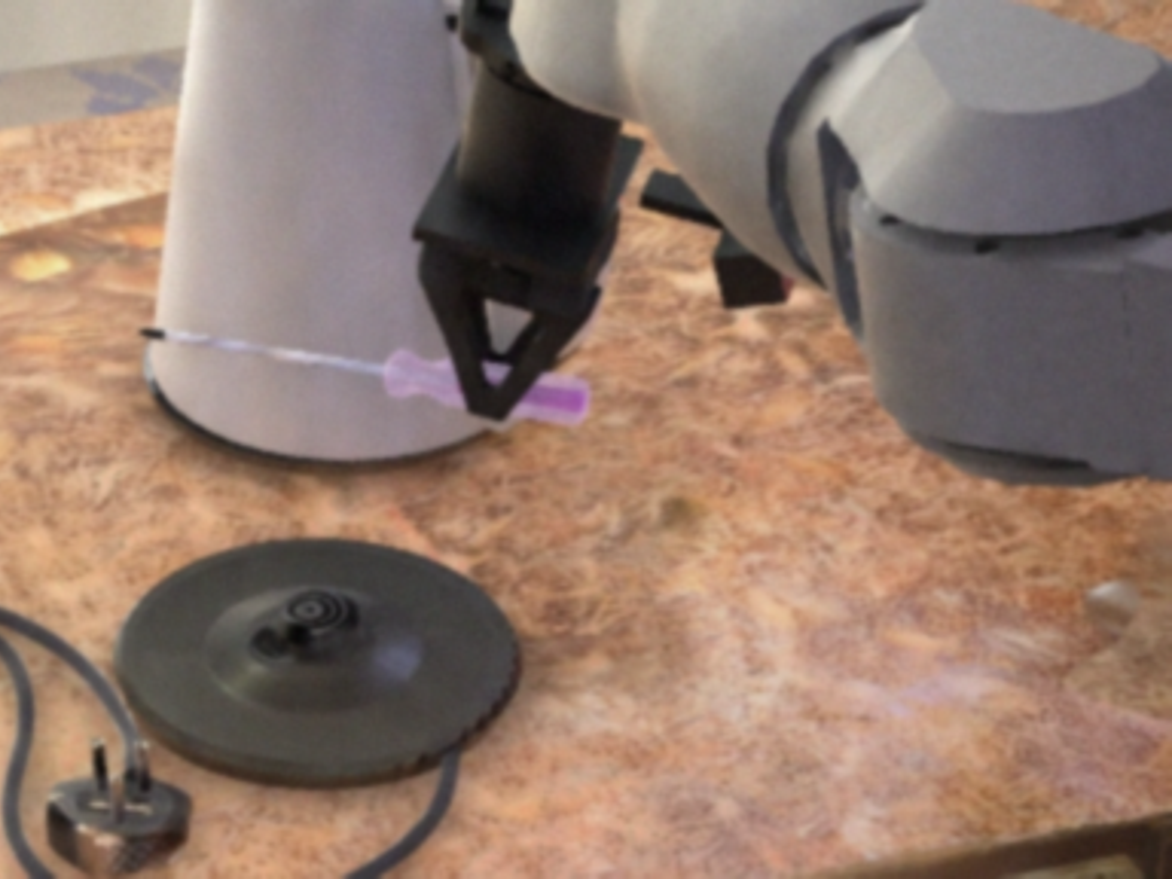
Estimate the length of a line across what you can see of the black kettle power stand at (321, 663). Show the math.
True size ~ 15.7 cm
Opposite edges: (113, 663), (521, 663)
Size in pixels = 521 - 113 = 408 px
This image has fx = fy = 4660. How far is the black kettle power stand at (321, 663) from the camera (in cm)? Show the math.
Depth = focal length * true size / size in pixels = 4660 * 15.7 / 408 = 179.3 cm
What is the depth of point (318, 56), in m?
1.840
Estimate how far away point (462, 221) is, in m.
1.708
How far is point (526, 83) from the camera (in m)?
1.679
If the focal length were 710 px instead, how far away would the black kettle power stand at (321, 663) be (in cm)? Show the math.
Depth = focal length * true size / size in pixels = 710 * 15.7 / 408 = 27.3 cm
